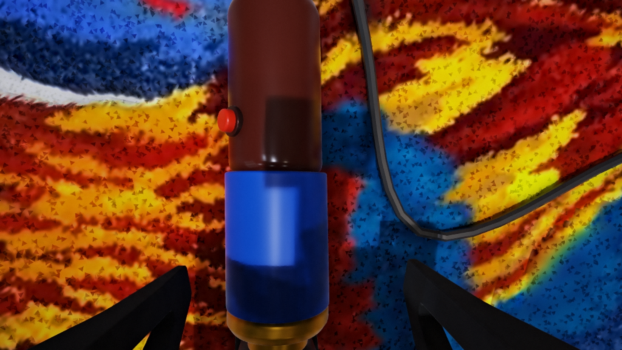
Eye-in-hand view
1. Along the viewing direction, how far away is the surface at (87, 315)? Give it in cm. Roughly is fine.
16
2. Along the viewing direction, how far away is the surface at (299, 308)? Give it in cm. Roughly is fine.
12
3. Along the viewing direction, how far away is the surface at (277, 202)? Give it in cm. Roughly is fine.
12
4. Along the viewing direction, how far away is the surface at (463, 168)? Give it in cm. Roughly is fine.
18
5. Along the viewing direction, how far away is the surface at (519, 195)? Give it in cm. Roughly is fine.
18
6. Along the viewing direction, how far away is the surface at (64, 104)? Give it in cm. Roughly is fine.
16
